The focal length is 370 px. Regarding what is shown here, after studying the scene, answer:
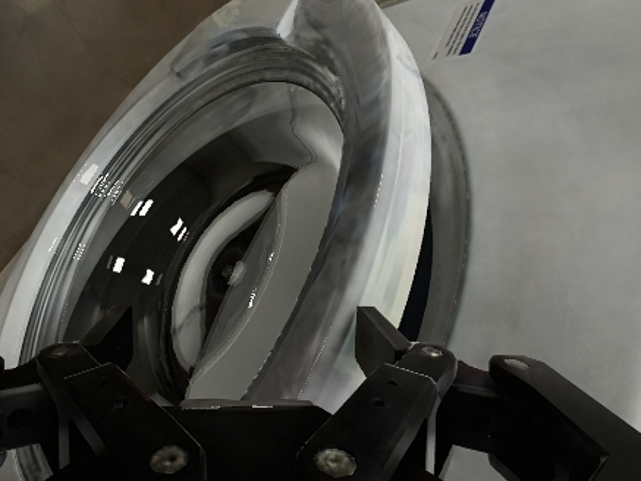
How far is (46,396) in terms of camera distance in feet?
0.29

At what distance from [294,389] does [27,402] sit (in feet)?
0.28

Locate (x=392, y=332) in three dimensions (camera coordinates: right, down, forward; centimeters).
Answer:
(1.9, 2.7, 13.4)

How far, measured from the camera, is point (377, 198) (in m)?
0.16

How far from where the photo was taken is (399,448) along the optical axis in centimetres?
7.3

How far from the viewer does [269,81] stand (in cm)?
36.1

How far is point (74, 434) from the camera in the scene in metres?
0.07

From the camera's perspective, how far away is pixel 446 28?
331 millimetres

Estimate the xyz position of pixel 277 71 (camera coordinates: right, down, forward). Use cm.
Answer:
(-4.5, -16.7, 34.0)

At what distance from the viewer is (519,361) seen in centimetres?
11.4

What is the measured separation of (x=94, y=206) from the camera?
44.0 cm

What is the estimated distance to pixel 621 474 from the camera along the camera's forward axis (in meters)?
0.08

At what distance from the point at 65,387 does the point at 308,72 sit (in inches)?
11.44

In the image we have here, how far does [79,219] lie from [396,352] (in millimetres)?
462

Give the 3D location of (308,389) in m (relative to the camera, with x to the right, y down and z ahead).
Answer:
(-0.008, 0.051, 0.146)

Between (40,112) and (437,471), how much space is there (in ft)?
2.87
